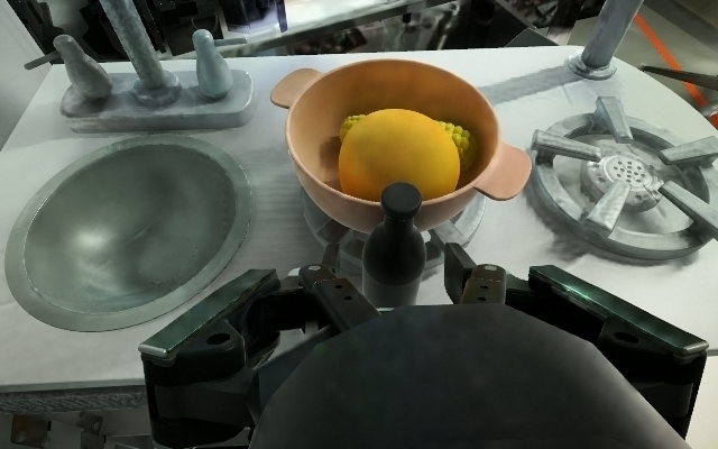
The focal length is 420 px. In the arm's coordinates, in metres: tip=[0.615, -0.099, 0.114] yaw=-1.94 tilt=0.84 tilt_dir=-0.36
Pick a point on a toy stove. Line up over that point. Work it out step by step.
Toy stove: pixel (608, 171)
Going straight down, the gripper lands at: (385, 311)
Offset right in the image: about 0.164 m
Offset up in the image: about 0.103 m
Image right, in the arm's axes = (cos(yaw), sin(yaw)) = (cos(-1.94), sin(-1.94)) = (-0.361, -0.933)
Image up, in the arm's axes = (-sin(yaw), cos(yaw)) = (0.933, -0.361)
Move = offset right * image right + offset up * image up = 0.164 * (-0.361, -0.933) + 0.103 * (0.933, -0.361) = (0.037, -0.190) m
Goal = tip + move = (0.615, -0.099) + (0.037, -0.190) = (0.652, -0.289) m
Distance to move = sqrt(0.037^2 + (-0.190)^2) = 0.194 m
Already lined up (within 0.02 m)? 0.194 >= 0.02, so no
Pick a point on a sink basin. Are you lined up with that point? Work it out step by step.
Sink basin: pixel (125, 260)
Going straight down, the gripper lands at: (385, 311)
Offset right in the image: about -0.205 m
Offset up in the image: about 0.064 m
Image right, in the arm's axes = (cos(yaw), sin(yaw)) = (cos(-1.94), sin(-1.94)) = (-0.361, -0.933)
Image up, in the arm's axes = (-sin(yaw), cos(yaw)) = (0.933, -0.361)
Move = offset right * image right + offset up * image up = -0.205 * (-0.361, -0.933) + 0.064 * (0.933, -0.361) = (0.134, 0.168) m
Goal = tip + move = (0.615, -0.099) + (0.134, 0.168) = (0.749, 0.069) m
Distance to move = sqrt(0.134^2 + 0.168^2) = 0.215 m
Lined up (within 0.02 m)? 0.215 >= 0.02, so no
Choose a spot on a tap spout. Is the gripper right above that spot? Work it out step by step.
Tap spout: pixel (129, 38)
Going straight down, the gripper lands at: (385, 311)
Offset right in the image: about -0.183 m
Offset up in the image: about 0.181 m
Image right, in the arm's axes = (cos(yaw), sin(yaw)) = (cos(-1.94), sin(-1.94)) = (-0.361, -0.933)
Image up, in the arm's axes = (-sin(yaw), cos(yaw)) = (0.933, -0.361)
Move = offset right * image right + offset up * image up = -0.183 * (-0.361, -0.933) + 0.181 * (0.933, -0.361) = (0.235, 0.105) m
Goal = tip + move = (0.615, -0.099) + (0.235, 0.105) = (0.850, 0.006) m
Distance to move = sqrt(0.235^2 + 0.105^2) = 0.257 m
Lined up (within 0.02 m)? 0.257 >= 0.02, so no
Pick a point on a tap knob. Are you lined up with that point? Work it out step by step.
Tap knob: pixel (218, 69)
Going straight down, the gripper lands at: (385, 311)
Offset right in the image: about -0.127 m
Offset up in the image: about 0.185 m
Image right, in the arm's axes = (cos(yaw), sin(yaw)) = (cos(-1.94), sin(-1.94)) = (-0.361, -0.933)
Image up, in the arm's axes = (-sin(yaw), cos(yaw)) = (0.933, -0.361)
Move = offset right * image right + offset up * image up = -0.127 * (-0.361, -0.933) + 0.185 * (0.933, -0.361) = (0.218, 0.052) m
Goal = tip + move = (0.615, -0.099) + (0.218, 0.052) = (0.833, -0.047) m
Distance to move = sqrt(0.218^2 + 0.052^2) = 0.224 m
Lined up (within 0.02 m)? 0.224 >= 0.02, so no
